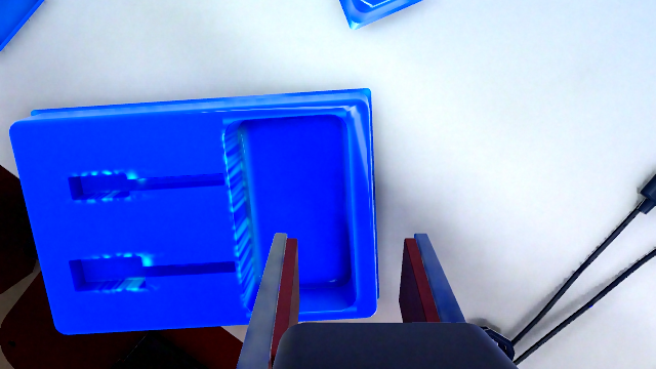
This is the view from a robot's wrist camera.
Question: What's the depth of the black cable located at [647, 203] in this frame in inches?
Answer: 8.1 inches

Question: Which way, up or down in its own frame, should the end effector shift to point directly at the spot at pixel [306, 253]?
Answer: down

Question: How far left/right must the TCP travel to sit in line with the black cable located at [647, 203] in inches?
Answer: right: 5.3 inches

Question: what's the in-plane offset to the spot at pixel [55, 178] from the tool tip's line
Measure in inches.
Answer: left: 4.6 inches, up: 0.0 inches

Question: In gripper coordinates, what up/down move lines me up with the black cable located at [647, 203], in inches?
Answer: down: 0.7 inches

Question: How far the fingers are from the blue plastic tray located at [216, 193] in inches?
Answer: 3.0 inches

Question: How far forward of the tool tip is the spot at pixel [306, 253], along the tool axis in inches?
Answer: 2.7 inches

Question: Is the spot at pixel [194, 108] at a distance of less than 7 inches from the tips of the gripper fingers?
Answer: yes

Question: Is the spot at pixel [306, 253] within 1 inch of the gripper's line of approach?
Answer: no

